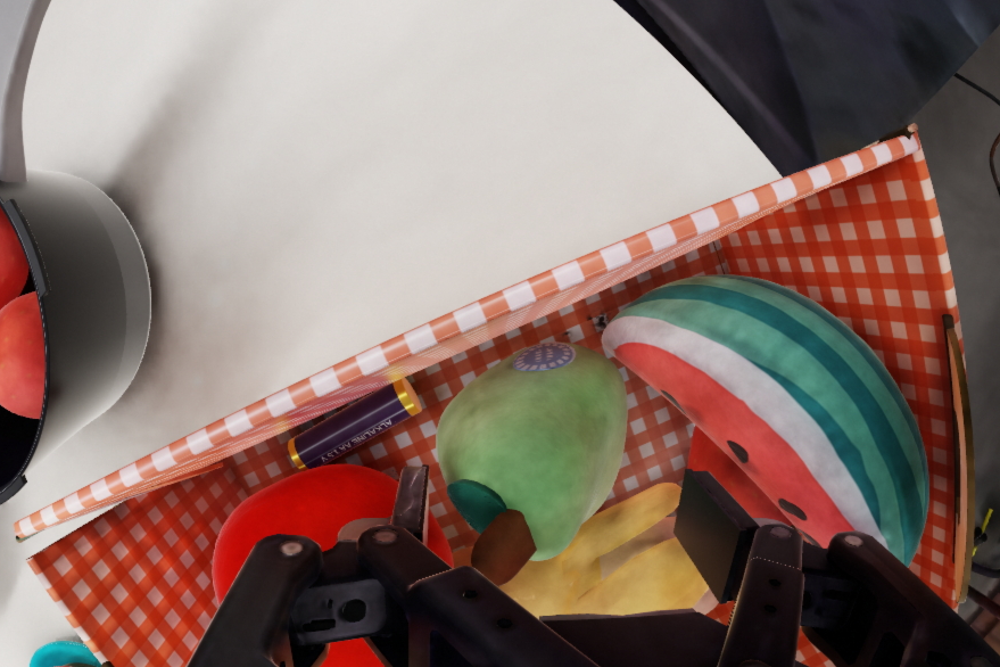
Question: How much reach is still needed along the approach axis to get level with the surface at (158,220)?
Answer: 5.7cm

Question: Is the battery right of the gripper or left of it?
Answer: left

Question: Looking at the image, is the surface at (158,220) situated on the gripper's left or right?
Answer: left

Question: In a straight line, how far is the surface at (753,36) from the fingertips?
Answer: 23.4cm

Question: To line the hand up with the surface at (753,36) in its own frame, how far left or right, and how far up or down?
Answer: right 11.4cm, up 17.4cm

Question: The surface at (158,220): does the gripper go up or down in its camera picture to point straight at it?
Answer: up

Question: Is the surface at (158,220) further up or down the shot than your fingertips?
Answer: up

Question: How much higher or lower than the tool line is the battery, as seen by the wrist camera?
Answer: up 0.4cm

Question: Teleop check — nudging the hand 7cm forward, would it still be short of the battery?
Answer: no

